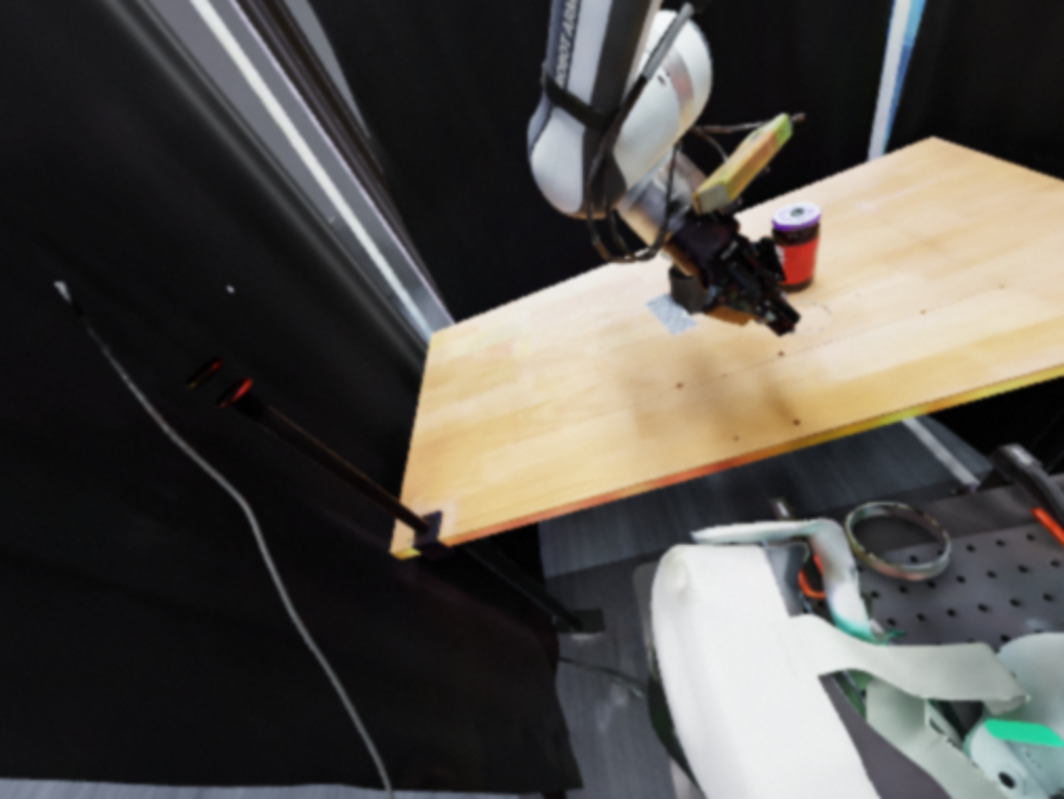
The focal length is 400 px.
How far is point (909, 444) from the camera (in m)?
1.282
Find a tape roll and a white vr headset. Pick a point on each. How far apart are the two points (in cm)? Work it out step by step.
Tape roll: at (926, 568), depth ≈ 38.4 cm
White vr headset: at (726, 604), depth ≈ 26.7 cm
Difference in the image plane ≈ 24.2 cm
Depth difference = 38.4 - 26.7 = 11.7 cm
Straight-line distance = √(difference in the image plane² + depth difference²) = √(24.2² + 11.7²) = 26.9 cm
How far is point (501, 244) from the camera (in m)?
1.191
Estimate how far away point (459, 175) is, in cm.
103.1
